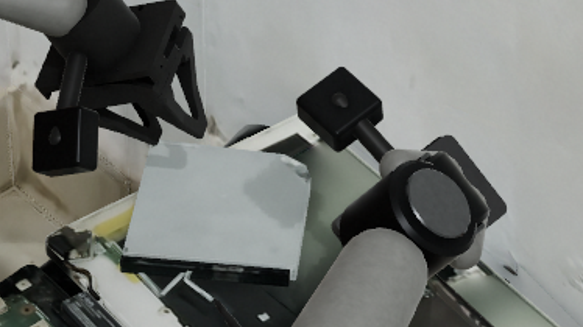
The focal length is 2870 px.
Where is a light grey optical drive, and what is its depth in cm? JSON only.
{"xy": [242, 239], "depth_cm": 205.1}
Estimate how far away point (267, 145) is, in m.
2.15
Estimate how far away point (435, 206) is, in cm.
167.7
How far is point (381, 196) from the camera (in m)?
1.68
